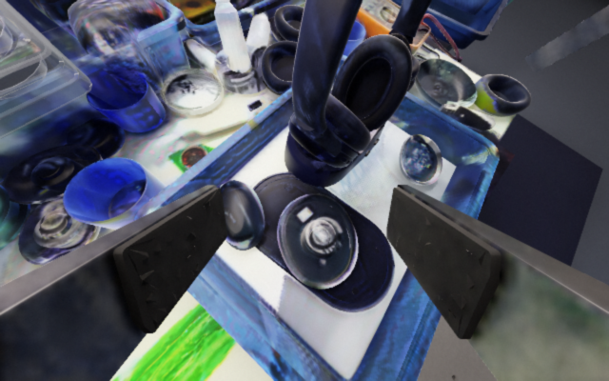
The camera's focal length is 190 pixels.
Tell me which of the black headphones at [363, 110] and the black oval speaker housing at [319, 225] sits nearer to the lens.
the black oval speaker housing
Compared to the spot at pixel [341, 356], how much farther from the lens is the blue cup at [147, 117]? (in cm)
7.3cm
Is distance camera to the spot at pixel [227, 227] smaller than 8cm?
no
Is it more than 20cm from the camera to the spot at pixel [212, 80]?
yes
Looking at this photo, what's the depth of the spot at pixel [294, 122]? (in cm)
15.3cm
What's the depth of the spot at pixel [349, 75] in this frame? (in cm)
20.1cm
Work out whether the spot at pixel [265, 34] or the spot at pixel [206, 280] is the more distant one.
the spot at pixel [265, 34]
